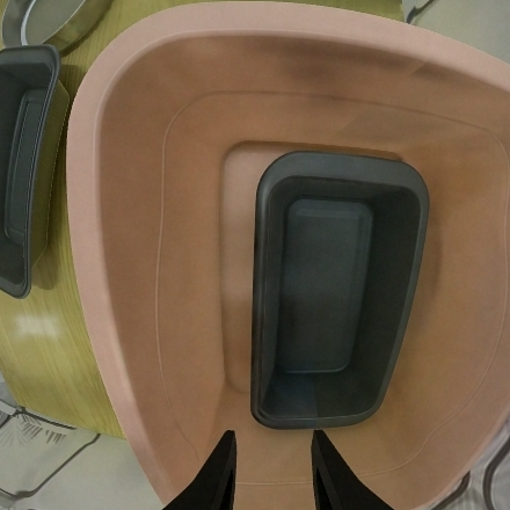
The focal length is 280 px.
**Need the left-right offset of the dark grey loaf pan at (342, 321) wrt the fingertips. Use millimeters. Reply in plain English.**
That's 71 mm right.

**Give me the range from the camera to the dark grey loaf pan at (342, 321). Use millimeters. Reply in plain English.**
Looks like 272 mm.

**What vertical jog, in the gripper's frame, puts the fingertips in line with point (42, 176) (millimeters)? Reply in plain English.**
Roughly 103 mm up.

**Does the TCP fall short of point (42, 176) after 300 mm along its heading? (yes/no)**
no

**distance camera point (183, 450)
Use millimeters. Reply in plain English.**
I'd say 146 mm.

**Relative to the TCP, is point (42, 176) off to the right? (yes/no)**
no

**To point the jaws dead-on at point (183, 450), how much should they move horizontally and vertically in the gripper frame (millimeters)? Reply in plain English.**
Shift 59 mm left and 75 mm down.

